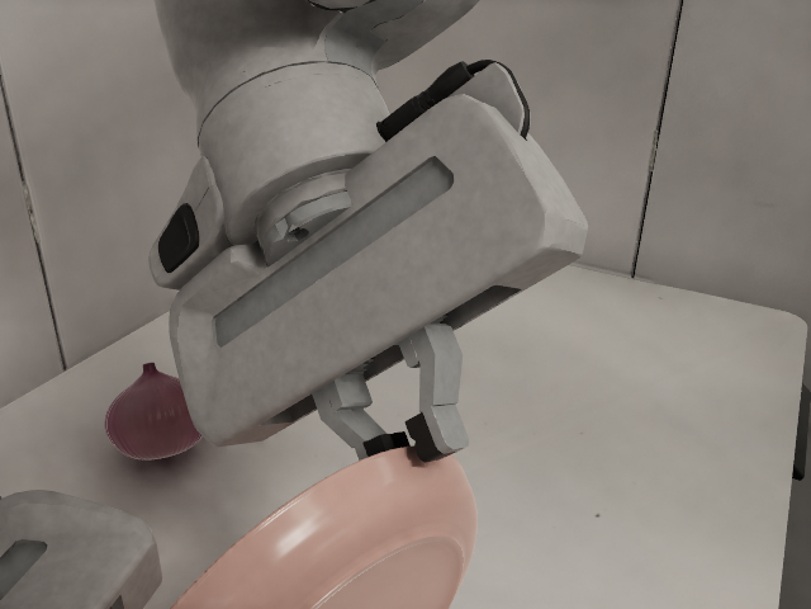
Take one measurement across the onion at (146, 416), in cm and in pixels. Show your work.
Actual span ≈ 6.0 cm
Edge pixels: (133, 383), (163, 457)
Apparent span = √((163 − 133)² + (457 − 383)²) = 80 px
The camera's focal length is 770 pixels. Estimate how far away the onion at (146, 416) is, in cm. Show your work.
Distance = focal length × actual span ÷ apparent span = 770 × 6.0 ÷ 80 = 57.8 cm
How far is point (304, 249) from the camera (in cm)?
32.7
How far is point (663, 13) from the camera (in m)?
0.771
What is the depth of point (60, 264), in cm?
66.7
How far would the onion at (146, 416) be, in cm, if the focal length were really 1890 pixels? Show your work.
Distance = focal length × actual span ÷ apparent span = 1890 × 6.0 ÷ 80 = 141.8 cm
